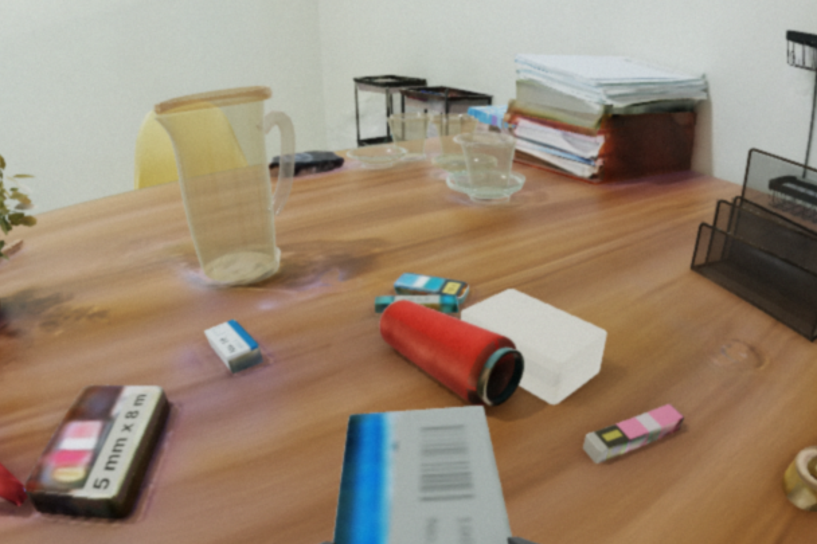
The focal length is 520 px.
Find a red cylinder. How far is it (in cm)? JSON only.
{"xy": [452, 361], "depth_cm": 33.8}
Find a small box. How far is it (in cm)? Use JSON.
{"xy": [421, 525], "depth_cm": 10.0}
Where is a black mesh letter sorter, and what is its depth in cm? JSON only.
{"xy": [765, 234], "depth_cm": 43.6}
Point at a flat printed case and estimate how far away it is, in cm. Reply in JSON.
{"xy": [129, 425], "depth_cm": 30.6}
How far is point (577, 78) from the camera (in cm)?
80.5
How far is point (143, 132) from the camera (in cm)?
159.6
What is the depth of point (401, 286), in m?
0.496
